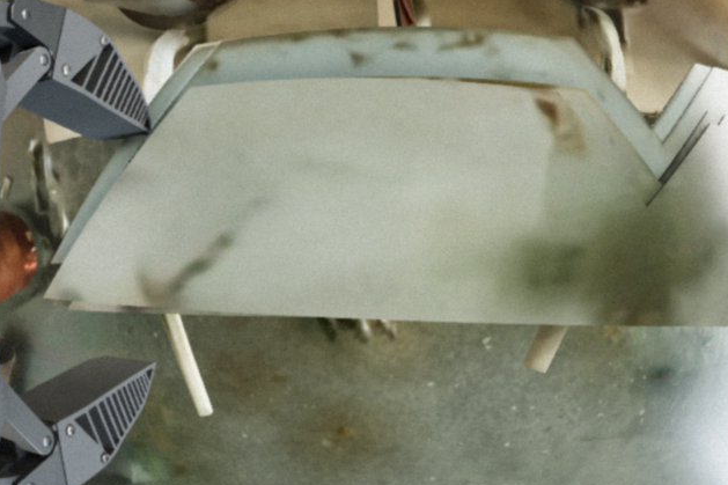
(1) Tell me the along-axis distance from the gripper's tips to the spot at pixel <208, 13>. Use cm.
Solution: around 1.9 cm
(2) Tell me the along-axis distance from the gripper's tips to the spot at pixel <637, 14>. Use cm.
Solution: around 0.8 cm
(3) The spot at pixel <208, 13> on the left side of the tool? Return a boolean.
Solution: false
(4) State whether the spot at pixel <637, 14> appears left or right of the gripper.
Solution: right
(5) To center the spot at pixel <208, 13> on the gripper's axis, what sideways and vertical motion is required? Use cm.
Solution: right by 1.7 cm and up by 11.6 cm
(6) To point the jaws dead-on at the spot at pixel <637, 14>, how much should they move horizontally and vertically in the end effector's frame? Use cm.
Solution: right by 22.5 cm and up by 11.6 cm
